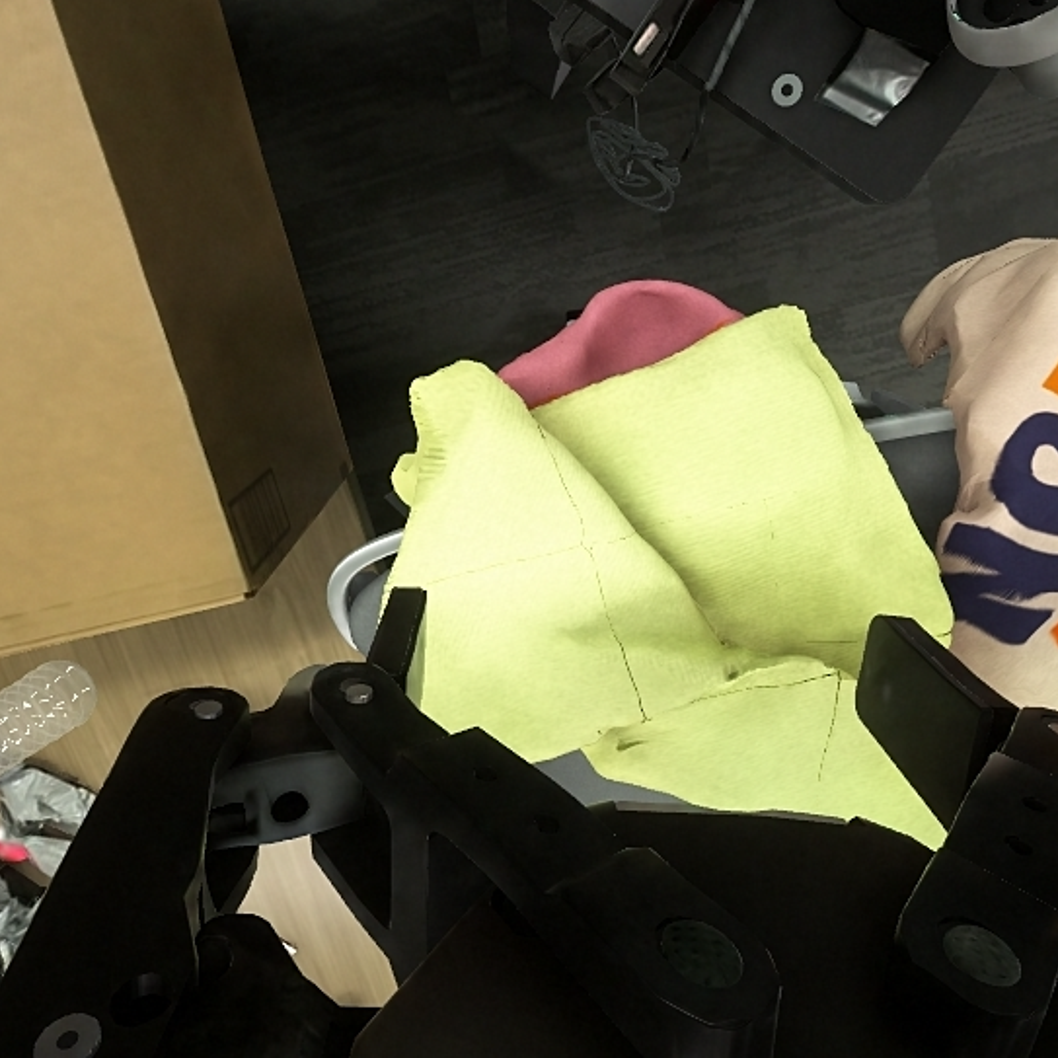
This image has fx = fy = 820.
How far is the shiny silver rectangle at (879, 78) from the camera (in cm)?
51.2
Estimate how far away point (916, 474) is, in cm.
28.6
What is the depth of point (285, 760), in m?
0.11
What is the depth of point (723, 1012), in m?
0.06
